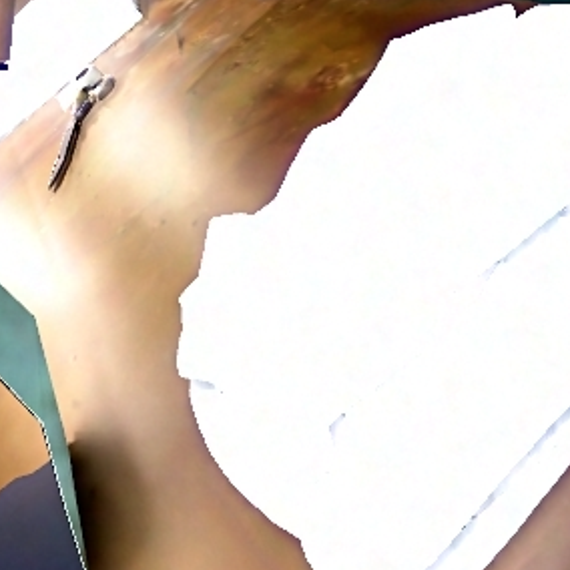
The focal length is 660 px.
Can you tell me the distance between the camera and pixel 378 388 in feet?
1.41

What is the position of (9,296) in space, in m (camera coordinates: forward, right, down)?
(0.460, -0.204, 0.009)

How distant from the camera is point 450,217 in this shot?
0.47 m

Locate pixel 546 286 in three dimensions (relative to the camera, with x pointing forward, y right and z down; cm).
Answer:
(40.3, 16.9, 0.2)

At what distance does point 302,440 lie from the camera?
1.420ft

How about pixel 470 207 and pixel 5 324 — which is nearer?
pixel 5 324

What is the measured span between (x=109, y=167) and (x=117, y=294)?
27.6 centimetres

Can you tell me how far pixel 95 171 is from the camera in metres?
0.91

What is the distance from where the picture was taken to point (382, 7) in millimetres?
740

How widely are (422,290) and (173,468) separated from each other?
0.765 feet

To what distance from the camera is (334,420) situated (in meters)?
0.43

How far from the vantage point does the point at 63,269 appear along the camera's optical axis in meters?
0.79

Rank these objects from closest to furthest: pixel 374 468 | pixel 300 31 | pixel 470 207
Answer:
pixel 374 468 < pixel 470 207 < pixel 300 31

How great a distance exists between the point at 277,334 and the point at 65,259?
1.358 ft

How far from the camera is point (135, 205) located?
0.78m

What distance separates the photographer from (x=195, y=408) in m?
0.51

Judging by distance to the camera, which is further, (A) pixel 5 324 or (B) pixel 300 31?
(B) pixel 300 31

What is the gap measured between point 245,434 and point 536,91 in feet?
1.15

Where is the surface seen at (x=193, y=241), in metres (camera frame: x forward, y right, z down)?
(0.668, -0.093, -0.044)

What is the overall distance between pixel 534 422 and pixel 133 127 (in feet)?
2.44

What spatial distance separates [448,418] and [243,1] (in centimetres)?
81.8

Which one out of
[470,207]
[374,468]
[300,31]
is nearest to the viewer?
[374,468]

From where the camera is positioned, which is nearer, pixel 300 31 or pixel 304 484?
pixel 304 484
